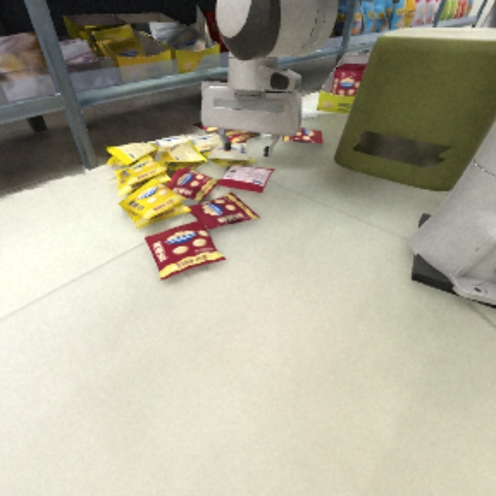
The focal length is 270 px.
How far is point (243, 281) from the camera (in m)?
0.396
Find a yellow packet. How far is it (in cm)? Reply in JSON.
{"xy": [130, 155], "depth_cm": 67.8}
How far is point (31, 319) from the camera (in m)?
0.355
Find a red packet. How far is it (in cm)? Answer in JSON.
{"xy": [257, 178], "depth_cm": 59.7}
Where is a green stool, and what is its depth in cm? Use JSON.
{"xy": [446, 83], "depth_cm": 47.8}
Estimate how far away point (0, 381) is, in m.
0.296
